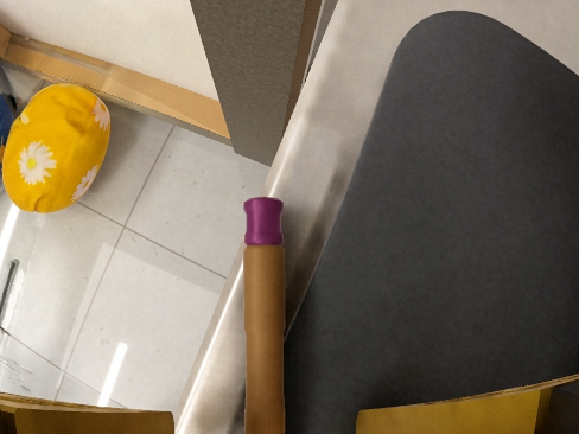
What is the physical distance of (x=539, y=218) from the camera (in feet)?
0.271

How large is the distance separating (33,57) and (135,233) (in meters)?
0.400

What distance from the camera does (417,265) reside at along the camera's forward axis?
7.9cm

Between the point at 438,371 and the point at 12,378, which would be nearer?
the point at 438,371

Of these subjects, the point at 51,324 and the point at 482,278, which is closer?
the point at 482,278

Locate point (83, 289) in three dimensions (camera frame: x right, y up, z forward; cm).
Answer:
(-38.4, -13.6, 64.9)

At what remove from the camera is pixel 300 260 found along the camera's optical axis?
81mm

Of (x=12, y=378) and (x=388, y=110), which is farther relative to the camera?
(x=12, y=378)

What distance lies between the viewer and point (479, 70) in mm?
84

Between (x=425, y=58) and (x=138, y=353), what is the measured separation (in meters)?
0.706

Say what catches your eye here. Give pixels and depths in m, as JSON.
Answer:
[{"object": "yellow floral cloth", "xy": [46, 154], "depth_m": 0.526}]

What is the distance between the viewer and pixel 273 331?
0.069 metres

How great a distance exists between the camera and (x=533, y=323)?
81 millimetres

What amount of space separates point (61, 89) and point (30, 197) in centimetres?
18.9

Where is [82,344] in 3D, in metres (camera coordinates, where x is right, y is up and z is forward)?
(-0.392, -0.244, 0.641)

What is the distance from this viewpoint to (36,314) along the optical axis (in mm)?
637

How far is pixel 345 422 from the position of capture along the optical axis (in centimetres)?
7.6

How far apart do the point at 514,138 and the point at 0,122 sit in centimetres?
77.2
